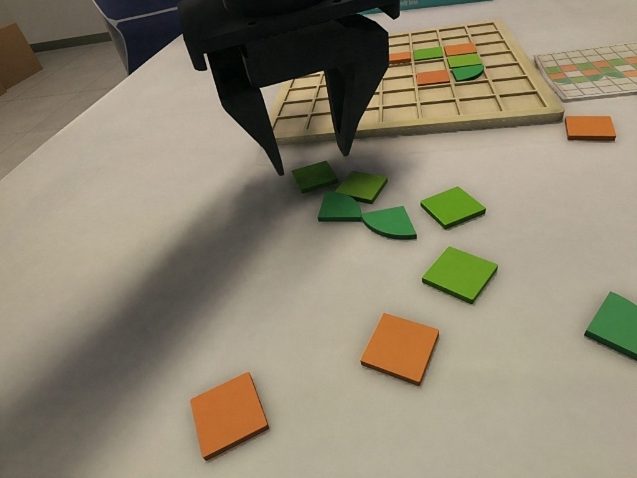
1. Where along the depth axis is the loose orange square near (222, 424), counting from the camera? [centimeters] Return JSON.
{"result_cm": 16.1}
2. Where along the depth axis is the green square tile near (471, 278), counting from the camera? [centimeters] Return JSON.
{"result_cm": 19.4}
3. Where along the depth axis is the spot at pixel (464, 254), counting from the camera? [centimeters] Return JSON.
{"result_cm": 20.6}
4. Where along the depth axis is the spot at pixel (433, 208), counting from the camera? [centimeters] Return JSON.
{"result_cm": 23.6}
